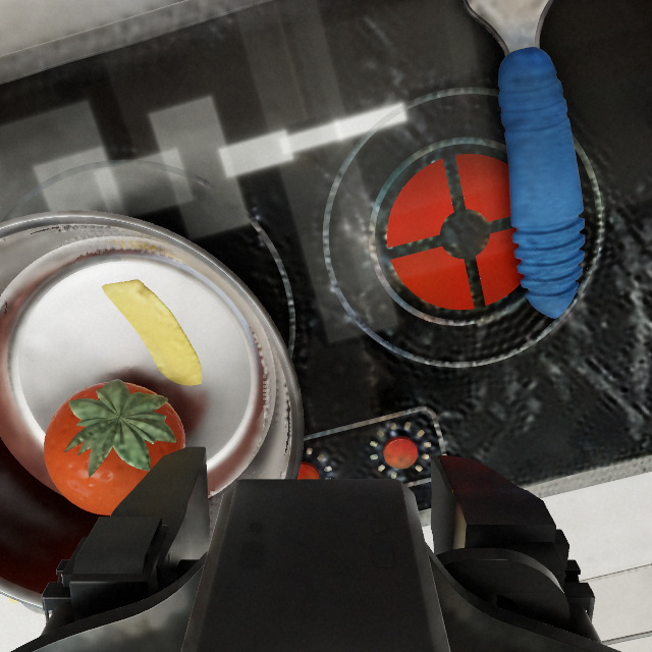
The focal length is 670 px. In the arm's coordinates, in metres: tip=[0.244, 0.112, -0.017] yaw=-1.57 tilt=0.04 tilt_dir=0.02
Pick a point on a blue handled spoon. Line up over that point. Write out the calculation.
Blue handled spoon: at (536, 148)
Where the gripper would land: (324, 382)
Offset right in the picture ~ 0.062 m
Offset up in the picture ~ 0.079 m
Picture right, in the arm's axes = (cos(yaw), sin(yaw)) = (cos(-1.57), sin(-1.57)) = (0.001, -1.000)
Picture up, in the arm's axes = (-sin(yaw), cos(yaw)) = (1.000, 0.001)
Move = offset right * picture right + offset up * picture up = 0.062 * (0.001, -1.000) + 0.079 * (1.000, 0.001) = (0.079, -0.062) m
Target = tip + move = (0.244, 0.112) + (0.079, -0.062) = (0.323, 0.050) m
Distance to move = sqrt(0.079**2 + (-0.062)**2) = 0.100 m
Lined up to begin with (within 0.02 m)? 0.100 >= 0.02, so no
